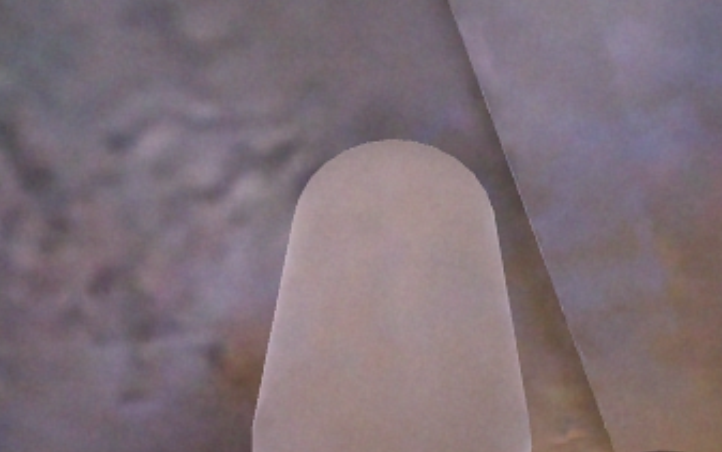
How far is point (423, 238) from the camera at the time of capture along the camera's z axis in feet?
0.46

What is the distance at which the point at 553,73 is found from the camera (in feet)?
0.52

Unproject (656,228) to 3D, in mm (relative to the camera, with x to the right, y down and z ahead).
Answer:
(53, 0, 173)

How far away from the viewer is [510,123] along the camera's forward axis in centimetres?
16.4

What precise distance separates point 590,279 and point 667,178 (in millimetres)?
24

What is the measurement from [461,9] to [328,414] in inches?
2.90

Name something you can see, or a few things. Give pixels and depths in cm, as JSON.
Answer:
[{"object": "squeeze bottle", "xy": [431, 363], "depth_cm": 11.5}]

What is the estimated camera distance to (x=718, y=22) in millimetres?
155

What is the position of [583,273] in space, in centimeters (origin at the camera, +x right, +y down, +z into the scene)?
(4.1, 0.9, 17.8)

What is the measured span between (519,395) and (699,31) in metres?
0.07

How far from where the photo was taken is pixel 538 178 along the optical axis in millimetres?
169

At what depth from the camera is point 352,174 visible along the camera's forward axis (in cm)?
16.0

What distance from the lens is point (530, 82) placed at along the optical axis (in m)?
0.16

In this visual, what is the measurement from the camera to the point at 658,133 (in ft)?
0.54
